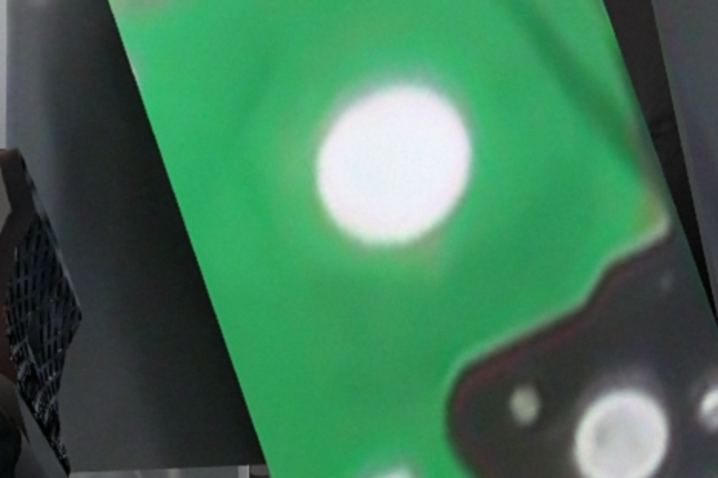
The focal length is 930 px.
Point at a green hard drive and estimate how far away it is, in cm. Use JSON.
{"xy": [351, 154], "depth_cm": 13.3}
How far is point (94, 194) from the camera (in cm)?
13.8
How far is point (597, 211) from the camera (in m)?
0.136
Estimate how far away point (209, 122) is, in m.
0.131
